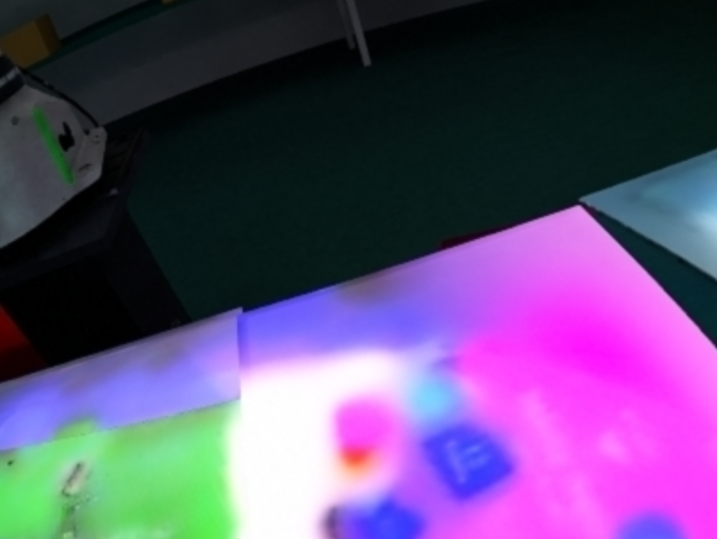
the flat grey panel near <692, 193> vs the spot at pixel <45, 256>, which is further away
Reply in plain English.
That's the spot at pixel <45, 256>.

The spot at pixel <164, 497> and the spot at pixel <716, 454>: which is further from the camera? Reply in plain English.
The spot at pixel <164, 497> is farther.

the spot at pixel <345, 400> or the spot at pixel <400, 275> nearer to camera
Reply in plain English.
The spot at pixel <345, 400>, by the look of it.

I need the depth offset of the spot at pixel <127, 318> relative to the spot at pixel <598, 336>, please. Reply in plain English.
27.9 centimetres more distance.

